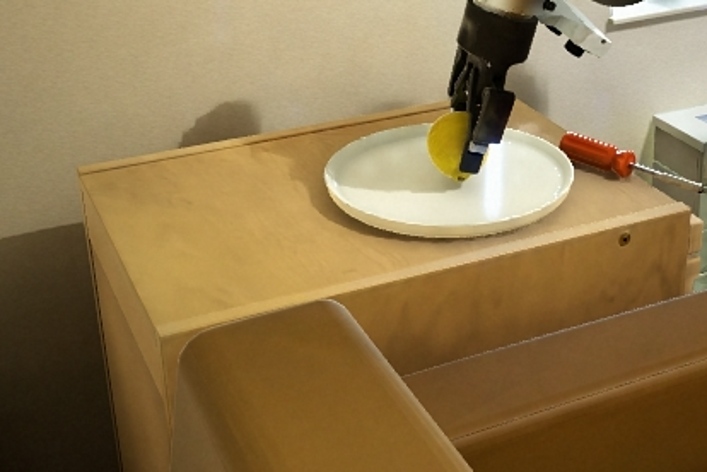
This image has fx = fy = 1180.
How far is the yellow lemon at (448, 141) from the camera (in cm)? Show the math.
Real span ≈ 6.8 cm
Opposite edges: (447, 113), (450, 177)
Apparent span = √((450 − 447)² + (177 − 113)²) = 64 px
Depth = focal length × real span / apparent span = 1180 × 6.8 / 64 = 125.4 cm
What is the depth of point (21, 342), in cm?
147.2
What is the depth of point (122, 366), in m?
1.277
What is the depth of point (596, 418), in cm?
98.6
